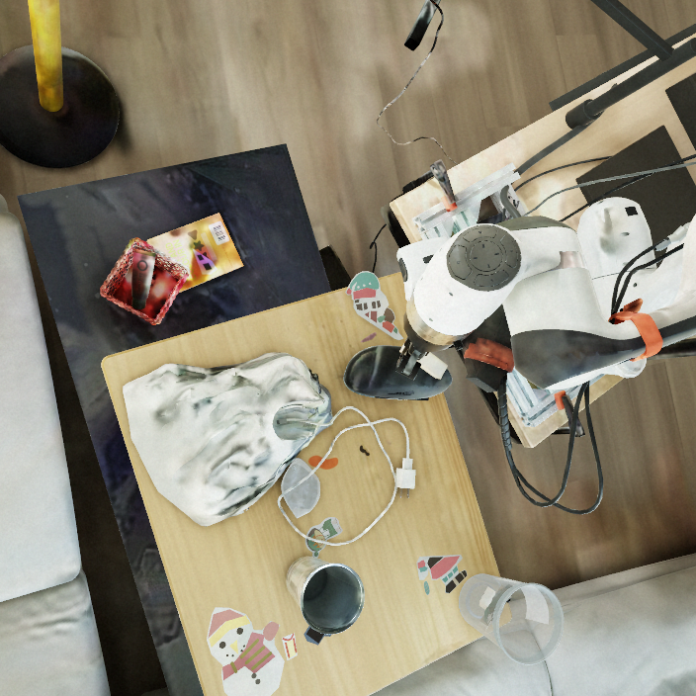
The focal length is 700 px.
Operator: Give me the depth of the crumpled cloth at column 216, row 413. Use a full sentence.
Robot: The crumpled cloth at column 216, row 413 sits 97 centimetres from the camera.
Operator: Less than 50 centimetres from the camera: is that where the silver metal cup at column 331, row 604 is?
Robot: no
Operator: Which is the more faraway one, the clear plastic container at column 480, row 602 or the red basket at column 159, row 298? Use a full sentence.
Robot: Between the clear plastic container at column 480, row 602 and the red basket at column 159, row 298, the one lying at greater depth is the red basket.
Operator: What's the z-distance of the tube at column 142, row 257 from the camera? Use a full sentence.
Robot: The distance between the camera and the tube at column 142, row 257 comes out to 146 centimetres.
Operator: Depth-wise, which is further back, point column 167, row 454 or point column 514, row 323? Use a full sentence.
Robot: When point column 167, row 454 and point column 514, row 323 are compared by camera distance, the farther is point column 167, row 454.
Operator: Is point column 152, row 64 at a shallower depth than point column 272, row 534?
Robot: no
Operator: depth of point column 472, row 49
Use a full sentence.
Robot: The distance between the lens and point column 472, row 49 is 238 centimetres.
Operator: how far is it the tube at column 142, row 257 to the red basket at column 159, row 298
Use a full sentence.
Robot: As the crow flies, the tube at column 142, row 257 to the red basket at column 159, row 298 is 11 centimetres.
